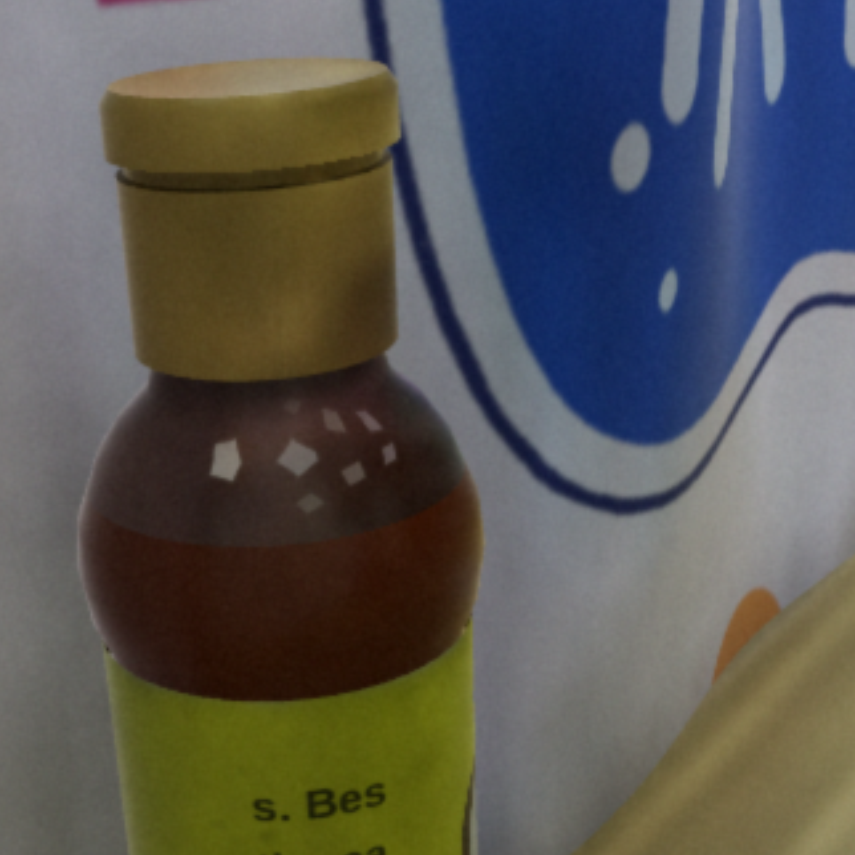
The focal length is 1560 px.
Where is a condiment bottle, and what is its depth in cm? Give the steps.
Position in the image: (298, 715)
Endpoints: (114, 728), (475, 728)
Span in the image = 475 - 114 = 361 px
Real span ≈ 4.4 cm
Depth = focal length * real span / span in the image = 1560 * 4.4 / 361 = 19.0 cm
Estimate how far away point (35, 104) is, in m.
0.21
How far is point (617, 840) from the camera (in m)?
0.36
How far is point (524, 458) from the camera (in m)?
0.30
